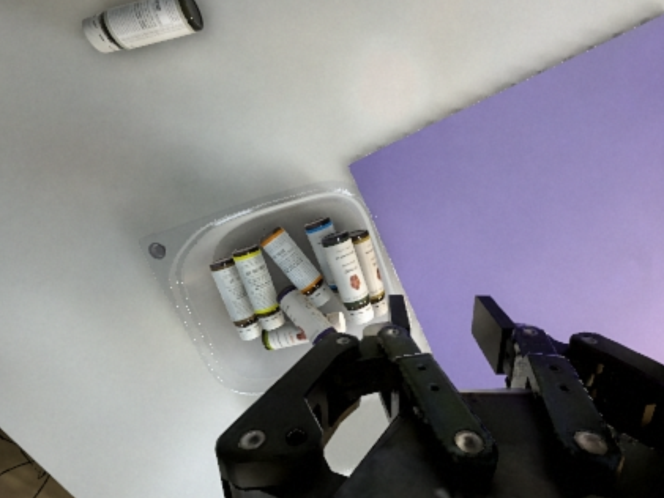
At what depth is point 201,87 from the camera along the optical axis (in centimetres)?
29.6

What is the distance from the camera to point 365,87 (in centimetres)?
27.5

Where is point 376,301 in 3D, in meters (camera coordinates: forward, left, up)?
(0.294, -0.044, -0.050)

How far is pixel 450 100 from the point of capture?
266 millimetres

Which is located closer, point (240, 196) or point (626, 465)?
point (626, 465)

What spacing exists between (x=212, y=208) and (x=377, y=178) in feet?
0.494

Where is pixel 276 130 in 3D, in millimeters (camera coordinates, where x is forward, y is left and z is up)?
(294, 40, 95)

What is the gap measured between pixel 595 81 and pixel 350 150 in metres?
0.195

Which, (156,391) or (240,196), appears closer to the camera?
(240,196)

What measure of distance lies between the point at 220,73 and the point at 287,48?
57mm

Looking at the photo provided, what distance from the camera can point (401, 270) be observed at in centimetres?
30.5

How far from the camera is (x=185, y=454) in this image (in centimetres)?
40.9

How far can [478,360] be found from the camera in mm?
317

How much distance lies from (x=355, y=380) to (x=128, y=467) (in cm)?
45.9

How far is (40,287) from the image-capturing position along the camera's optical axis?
1.216ft

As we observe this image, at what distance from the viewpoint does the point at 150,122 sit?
310 millimetres

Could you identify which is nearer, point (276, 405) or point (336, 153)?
point (276, 405)

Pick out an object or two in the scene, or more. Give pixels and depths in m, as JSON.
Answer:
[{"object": "white bottle", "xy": [251, 273], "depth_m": 0.303}]
